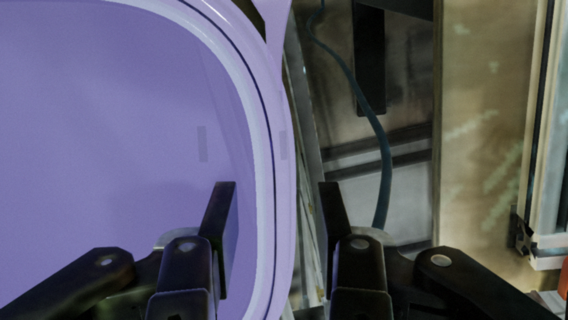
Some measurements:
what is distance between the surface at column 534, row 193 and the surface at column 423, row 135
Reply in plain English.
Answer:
Somewhere around 78.1 centimeters.
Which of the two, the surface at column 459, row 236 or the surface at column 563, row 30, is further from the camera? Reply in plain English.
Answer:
Looks like the surface at column 459, row 236.
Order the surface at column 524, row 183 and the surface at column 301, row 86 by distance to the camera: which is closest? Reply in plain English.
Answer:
The surface at column 301, row 86 sits closer.
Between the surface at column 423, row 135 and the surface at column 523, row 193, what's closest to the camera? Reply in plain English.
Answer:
The surface at column 523, row 193 is closer.
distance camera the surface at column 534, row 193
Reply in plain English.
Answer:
34.4 centimeters, roughly.
